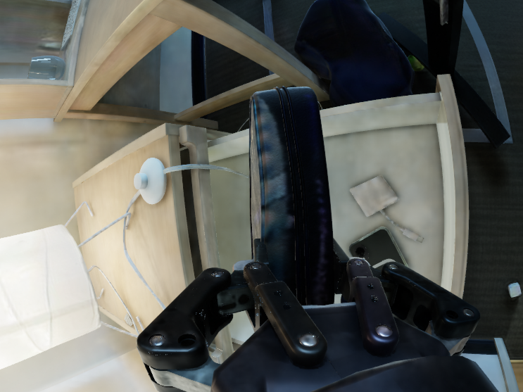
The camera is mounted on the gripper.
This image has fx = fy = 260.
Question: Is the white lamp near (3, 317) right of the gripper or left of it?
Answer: Left.

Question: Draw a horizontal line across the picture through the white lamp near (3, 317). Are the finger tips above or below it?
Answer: Above.

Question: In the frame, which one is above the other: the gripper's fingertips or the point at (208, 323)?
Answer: The gripper's fingertips.

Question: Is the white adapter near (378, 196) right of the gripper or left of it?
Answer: Right.

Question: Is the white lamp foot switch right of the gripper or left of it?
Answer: Left.

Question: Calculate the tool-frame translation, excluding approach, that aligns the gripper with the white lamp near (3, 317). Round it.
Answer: Left: 15 inches, down: 4 inches.

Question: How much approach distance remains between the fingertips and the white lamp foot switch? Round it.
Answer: 8 inches.

